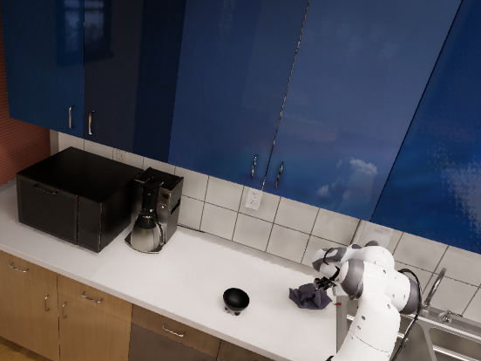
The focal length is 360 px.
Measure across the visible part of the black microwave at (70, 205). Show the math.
Real size: about 52.0 cm
Edges: (60, 238), (88, 151)
Apparent size = sqrt((88 - 60)^2 + (238 - 151)^2) = 91 px
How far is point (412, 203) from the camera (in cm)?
132.6
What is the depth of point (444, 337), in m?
1.735
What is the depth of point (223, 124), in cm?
145.3
